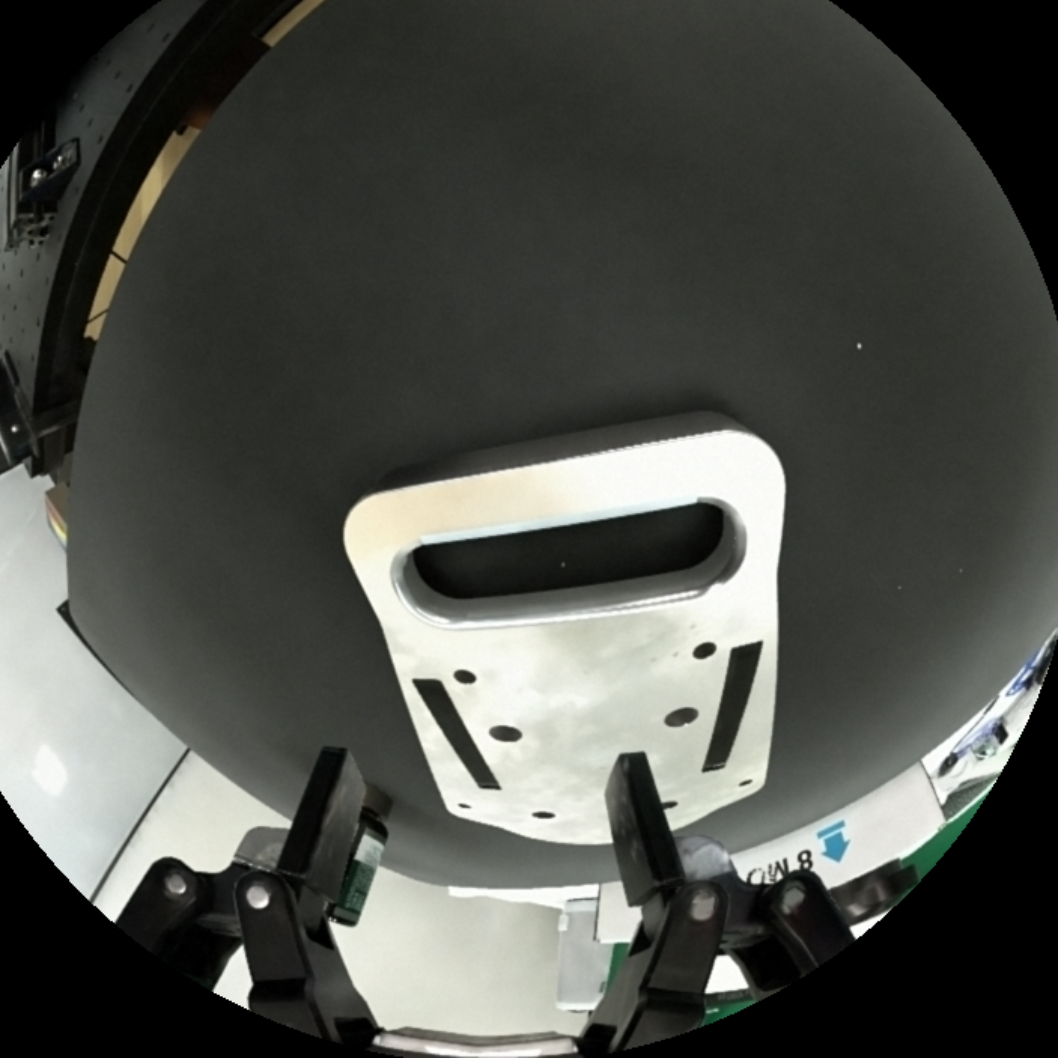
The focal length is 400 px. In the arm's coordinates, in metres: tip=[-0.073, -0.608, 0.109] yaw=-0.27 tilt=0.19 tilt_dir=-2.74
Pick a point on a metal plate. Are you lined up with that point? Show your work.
Metal plate: at (619, 667)
Spot straight below the gripper: (503, 662)
Gap right in the picture ≈ 0.037 m
Gap up in the picture ≈ 0.001 m
Picture right, in the arm's axes = (cos(yaw), sin(yaw)) = (cos(-0.27), sin(-0.27)) = (0.964, -0.267)
Picture up, in the arm's axes = (-sin(yaw), cos(yaw)) = (0.267, 0.964)
Move = gap right × picture right + gap up × picture up = 0.037 × (0.964, -0.267) + 0.001 × (0.267, 0.964) = (0.036, -0.009) m
New position = tip + move = (-0.073, -0.608) + (0.036, -0.009) = (-0.037, -0.617) m
Length of the move = √(0.036² + (-0.009)²) = 0.037 m
Lined up (within 0.02 m)? 0.037 ≥ 0.02, so no
